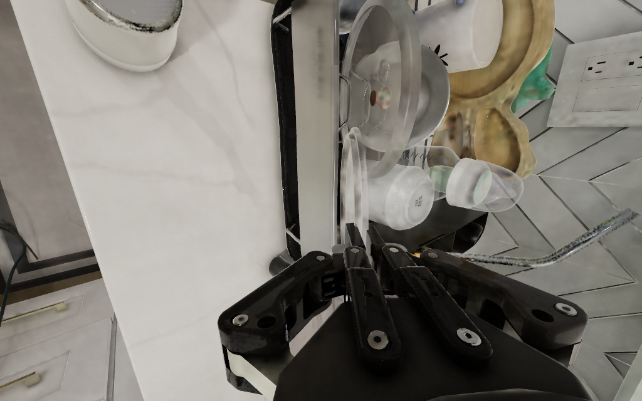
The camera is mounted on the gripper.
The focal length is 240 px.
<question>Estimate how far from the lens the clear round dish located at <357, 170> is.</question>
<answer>Approximately 16.5 cm.</answer>
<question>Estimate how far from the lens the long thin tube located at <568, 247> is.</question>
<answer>Approximately 18.3 cm.</answer>
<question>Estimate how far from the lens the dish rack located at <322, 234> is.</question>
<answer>Approximately 25.3 cm.</answer>
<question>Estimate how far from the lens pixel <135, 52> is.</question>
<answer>Approximately 17.2 cm.</answer>
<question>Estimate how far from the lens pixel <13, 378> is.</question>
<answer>Approximately 52.7 cm.</answer>
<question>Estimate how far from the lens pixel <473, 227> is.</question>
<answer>Approximately 39.4 cm.</answer>
